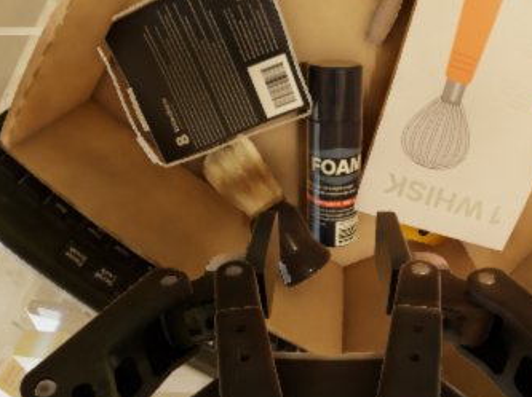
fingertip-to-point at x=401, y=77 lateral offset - 45 mm to the right.
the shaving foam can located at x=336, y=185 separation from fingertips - 99 mm.
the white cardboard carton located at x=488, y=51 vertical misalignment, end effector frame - 65 mm up.
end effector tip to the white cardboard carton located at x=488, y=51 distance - 148 mm.
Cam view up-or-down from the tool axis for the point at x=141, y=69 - Up.
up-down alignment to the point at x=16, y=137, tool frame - 31 mm up.
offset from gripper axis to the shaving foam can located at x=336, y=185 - 7 mm to the right, 21 mm down.
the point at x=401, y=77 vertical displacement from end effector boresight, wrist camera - 47 mm up.
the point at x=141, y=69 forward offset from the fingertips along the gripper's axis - 94 mm.
